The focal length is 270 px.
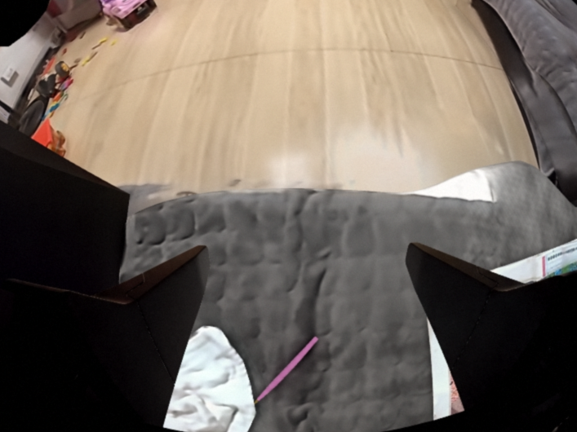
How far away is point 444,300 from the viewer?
0.080 metres

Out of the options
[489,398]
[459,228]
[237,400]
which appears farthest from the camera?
[459,228]

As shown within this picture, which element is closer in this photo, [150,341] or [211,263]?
[150,341]

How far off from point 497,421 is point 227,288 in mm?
330

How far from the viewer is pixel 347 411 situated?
26.5 centimetres

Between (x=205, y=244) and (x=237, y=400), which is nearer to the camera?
(x=237, y=400)

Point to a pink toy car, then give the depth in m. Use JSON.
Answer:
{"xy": [125, 8], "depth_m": 0.967}

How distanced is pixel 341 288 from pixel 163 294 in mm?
266

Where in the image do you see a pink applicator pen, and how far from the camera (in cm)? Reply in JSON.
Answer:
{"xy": [270, 388], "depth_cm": 27.7}

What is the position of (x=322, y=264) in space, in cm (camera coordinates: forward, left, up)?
(31.9, -4.1, -5.9)

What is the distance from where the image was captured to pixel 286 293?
31.6 centimetres

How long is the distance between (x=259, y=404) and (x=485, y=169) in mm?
463

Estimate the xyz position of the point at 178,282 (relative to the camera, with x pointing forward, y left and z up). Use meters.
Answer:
(0.080, 0.036, -0.021)

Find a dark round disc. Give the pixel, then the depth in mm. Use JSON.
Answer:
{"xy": [33, 115], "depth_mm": 1000}

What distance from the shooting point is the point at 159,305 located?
0.069m

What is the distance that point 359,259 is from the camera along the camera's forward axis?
1.035 feet

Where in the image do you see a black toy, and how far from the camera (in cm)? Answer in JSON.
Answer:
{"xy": [47, 85], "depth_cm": 102.3}

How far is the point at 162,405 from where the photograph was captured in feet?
0.204

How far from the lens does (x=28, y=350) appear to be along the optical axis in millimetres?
35

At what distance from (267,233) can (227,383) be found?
198 millimetres

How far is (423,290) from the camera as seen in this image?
9.3 centimetres
